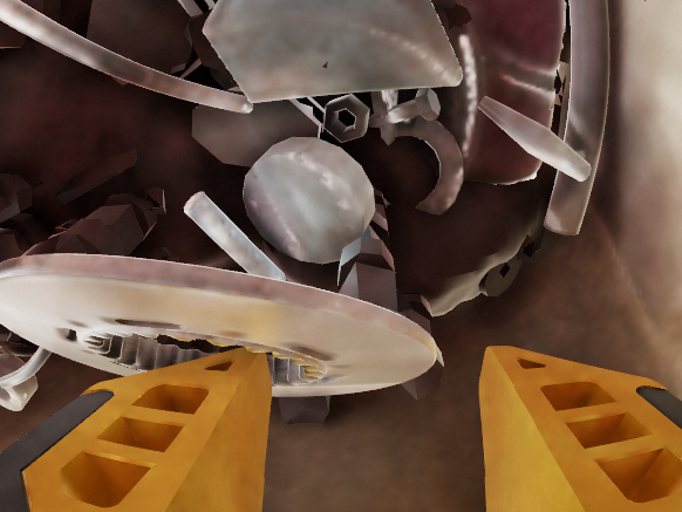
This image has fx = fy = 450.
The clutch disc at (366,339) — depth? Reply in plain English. The clutch disc at (366,339) sits 7.1 cm from the camera.
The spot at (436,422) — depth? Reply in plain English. The spot at (436,422) sits 12.9 cm from the camera.
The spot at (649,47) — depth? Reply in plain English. The spot at (649,47) sits 9.5 cm from the camera.
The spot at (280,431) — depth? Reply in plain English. The spot at (280,431) sits 13.4 cm from the camera.
